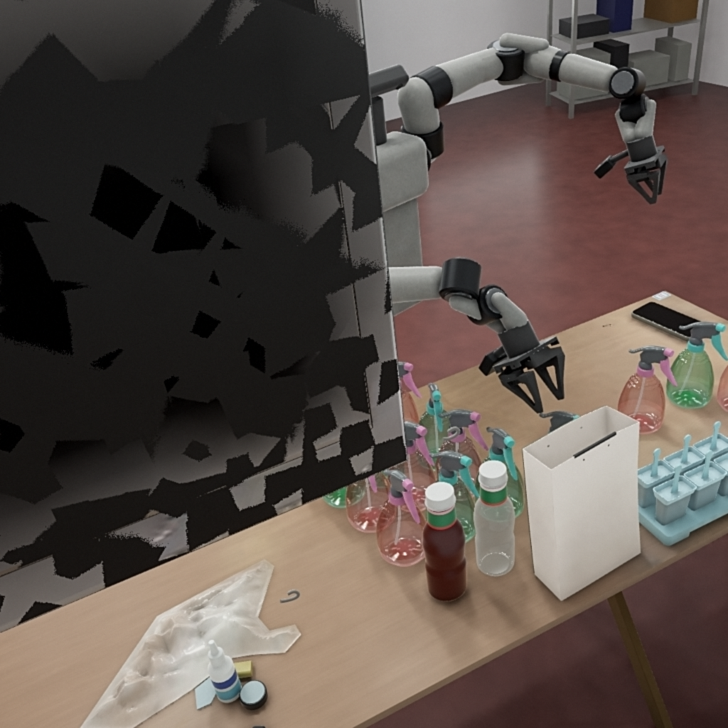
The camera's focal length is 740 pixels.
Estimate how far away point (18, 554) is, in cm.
64.1
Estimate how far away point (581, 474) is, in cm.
108.0
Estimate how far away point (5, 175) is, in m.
0.50
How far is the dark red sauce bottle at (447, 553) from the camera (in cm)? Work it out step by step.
Real span ~ 6.1 cm
Edge pixels: (425, 556), (464, 551)
Span in the image = sqrt((464 - 425)**2 + (556 - 551)**2) = 39 px
Distance from the camera = focal length * real span / span in the image = 740 * 6.1 / 39 = 115.7 cm
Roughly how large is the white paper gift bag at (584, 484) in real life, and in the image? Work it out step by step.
Real span ~ 26.5 cm
Edge pixels: (579, 416), (593, 582)
Span in the image = sqrt((593 - 579)**2 + (582 - 416)**2) = 167 px
